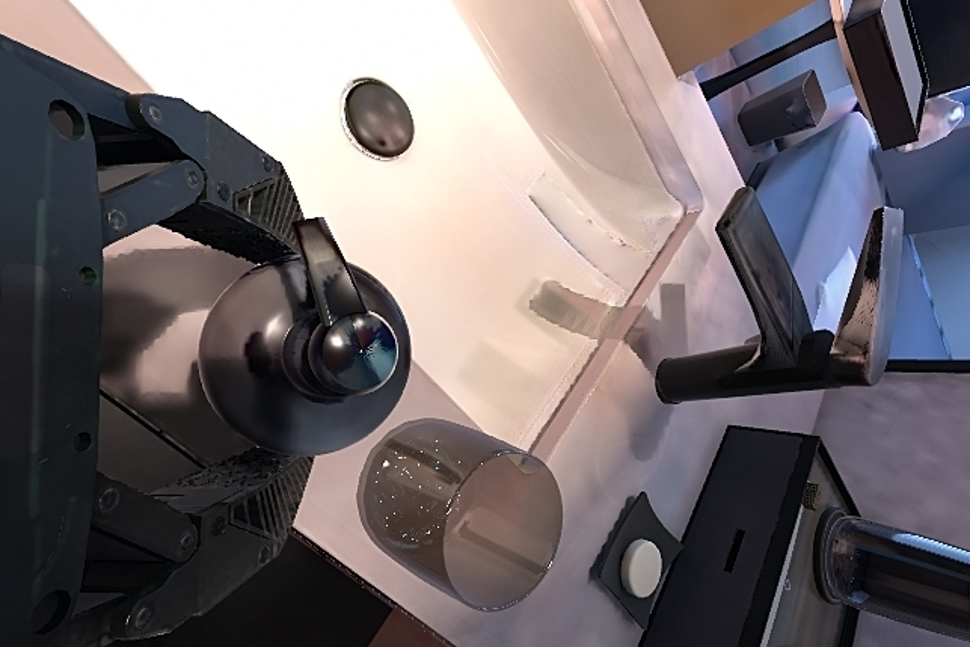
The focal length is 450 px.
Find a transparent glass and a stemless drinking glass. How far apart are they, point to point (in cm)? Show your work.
Transparent glass: at (930, 572), depth ~ 36.1 cm
Stemless drinking glass: at (497, 528), depth ~ 25.5 cm
Offset across the image ~ 36.0 cm
Depth offset = 36.1 - 25.5 = 10.6 cm
Distance = sqrt(offset across the image**2 + depth offset**2) = sqrt(36.0**2 + 10.6**2) = 37.5 cm
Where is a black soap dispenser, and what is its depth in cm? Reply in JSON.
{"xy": [326, 331], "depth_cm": 11.4}
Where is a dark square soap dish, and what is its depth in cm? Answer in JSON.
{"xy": [641, 515], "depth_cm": 38.7}
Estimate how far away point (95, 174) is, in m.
0.07
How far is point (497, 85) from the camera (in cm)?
48.9
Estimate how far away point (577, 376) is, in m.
0.40
